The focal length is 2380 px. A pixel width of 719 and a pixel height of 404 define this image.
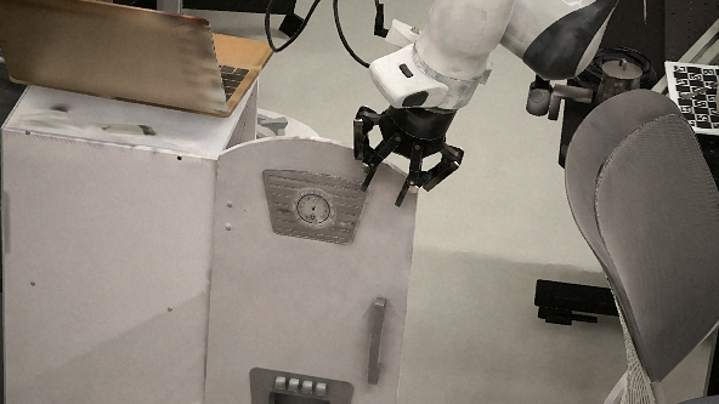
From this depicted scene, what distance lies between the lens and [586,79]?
3368 millimetres

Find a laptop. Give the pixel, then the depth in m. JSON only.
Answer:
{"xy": [78, 61], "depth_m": 3.031}

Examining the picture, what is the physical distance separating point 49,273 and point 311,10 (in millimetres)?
568

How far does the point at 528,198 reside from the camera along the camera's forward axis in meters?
4.64

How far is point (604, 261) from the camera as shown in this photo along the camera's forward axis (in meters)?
2.60

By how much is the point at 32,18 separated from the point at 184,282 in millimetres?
391

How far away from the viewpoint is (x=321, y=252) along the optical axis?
3.00m

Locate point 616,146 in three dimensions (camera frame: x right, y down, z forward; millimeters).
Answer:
(307, -67, 2845)

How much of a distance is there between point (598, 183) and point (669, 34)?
2.630 feet

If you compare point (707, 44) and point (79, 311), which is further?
point (707, 44)

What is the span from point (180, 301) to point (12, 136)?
30.5 cm

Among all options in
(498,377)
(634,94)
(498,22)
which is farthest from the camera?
(498,377)

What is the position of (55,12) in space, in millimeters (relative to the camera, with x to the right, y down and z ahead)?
(-376, -234, 2945)

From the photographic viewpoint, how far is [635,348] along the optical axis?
2640 mm

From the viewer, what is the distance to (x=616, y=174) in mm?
2835

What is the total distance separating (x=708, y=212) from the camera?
9.840 feet

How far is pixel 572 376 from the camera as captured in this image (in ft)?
13.50
